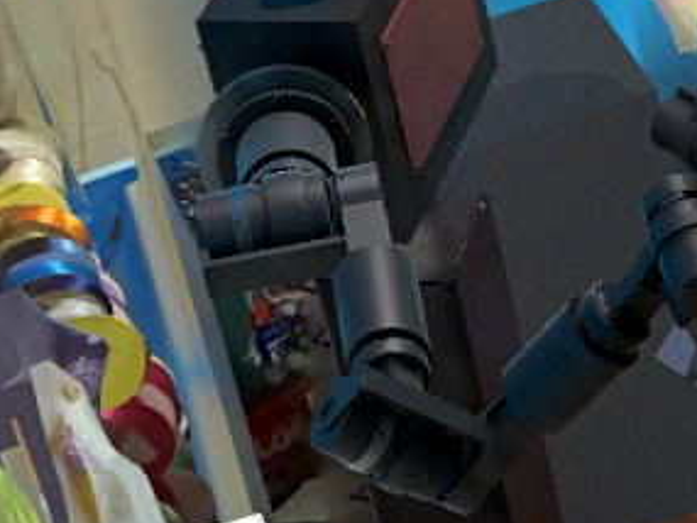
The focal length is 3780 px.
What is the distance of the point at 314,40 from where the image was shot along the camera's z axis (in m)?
3.602

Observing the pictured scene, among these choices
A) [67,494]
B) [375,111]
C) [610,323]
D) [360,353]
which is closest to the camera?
[610,323]

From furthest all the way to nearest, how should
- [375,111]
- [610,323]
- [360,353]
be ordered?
[375,111] → [360,353] → [610,323]

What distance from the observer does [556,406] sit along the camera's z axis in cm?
304.2

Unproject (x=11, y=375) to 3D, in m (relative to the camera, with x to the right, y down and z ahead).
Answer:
(-0.349, 0.117, 3.916)

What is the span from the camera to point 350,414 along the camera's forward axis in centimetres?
306.7

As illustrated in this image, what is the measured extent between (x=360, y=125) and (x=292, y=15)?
126mm

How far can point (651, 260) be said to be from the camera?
2961 mm

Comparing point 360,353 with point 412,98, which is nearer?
point 360,353

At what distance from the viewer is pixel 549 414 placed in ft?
9.999

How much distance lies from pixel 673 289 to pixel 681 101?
1006 millimetres

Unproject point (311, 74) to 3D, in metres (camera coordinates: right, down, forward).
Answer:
(-0.035, -0.176, 3.563)

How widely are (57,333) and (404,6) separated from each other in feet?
1.776

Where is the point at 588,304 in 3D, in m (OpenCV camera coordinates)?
(0.191, 0.034, 3.006)

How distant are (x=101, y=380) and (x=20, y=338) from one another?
0.310 feet

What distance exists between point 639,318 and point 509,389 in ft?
0.416

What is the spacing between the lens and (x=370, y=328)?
10.488 ft

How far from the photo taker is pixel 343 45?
3.595m

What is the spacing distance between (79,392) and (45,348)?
5.8cm

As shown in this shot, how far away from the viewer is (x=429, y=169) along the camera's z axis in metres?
3.768

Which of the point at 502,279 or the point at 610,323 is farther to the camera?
the point at 502,279

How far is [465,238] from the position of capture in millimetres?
3907
